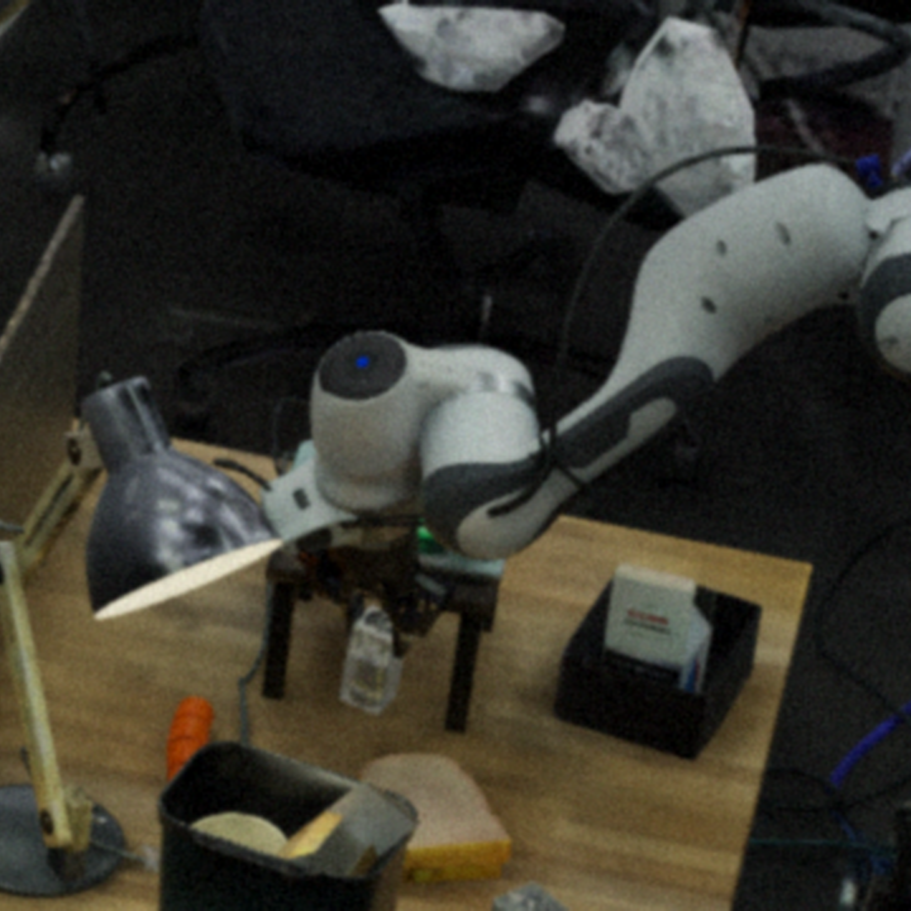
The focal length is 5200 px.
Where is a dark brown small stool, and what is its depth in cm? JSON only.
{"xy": [474, 603], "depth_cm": 439.0}
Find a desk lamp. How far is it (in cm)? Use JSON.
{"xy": [201, 517], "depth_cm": 387.5}
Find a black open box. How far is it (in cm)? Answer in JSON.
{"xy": [644, 707], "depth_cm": 446.9}
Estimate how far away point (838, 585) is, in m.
6.083
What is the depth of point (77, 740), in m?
4.404
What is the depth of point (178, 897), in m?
4.074
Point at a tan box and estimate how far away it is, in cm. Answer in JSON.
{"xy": [360, 821], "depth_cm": 403.8}
